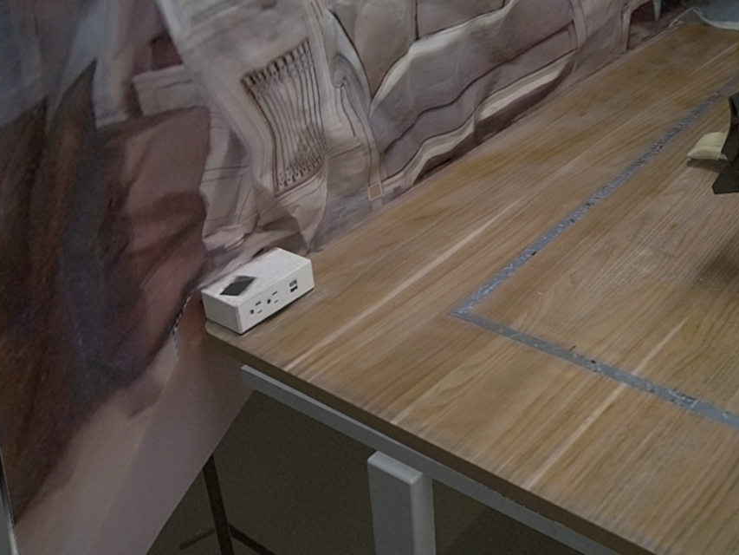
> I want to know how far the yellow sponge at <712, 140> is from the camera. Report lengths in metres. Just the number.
1.56
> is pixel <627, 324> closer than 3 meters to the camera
yep
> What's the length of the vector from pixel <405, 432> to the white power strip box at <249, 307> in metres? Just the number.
0.29
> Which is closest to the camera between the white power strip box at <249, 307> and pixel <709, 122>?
white power strip box at <249, 307>
